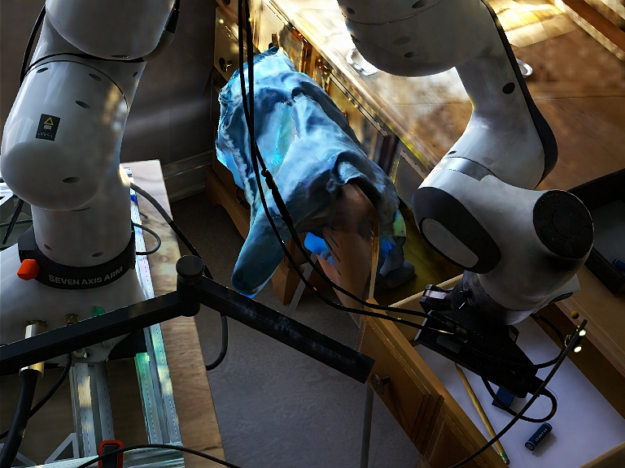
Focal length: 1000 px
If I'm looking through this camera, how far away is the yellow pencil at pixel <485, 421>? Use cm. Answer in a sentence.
The depth is 140cm.
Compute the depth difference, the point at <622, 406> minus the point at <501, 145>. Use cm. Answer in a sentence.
The point at <622, 406> sits 43cm further back.
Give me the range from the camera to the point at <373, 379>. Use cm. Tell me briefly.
Around 138cm.
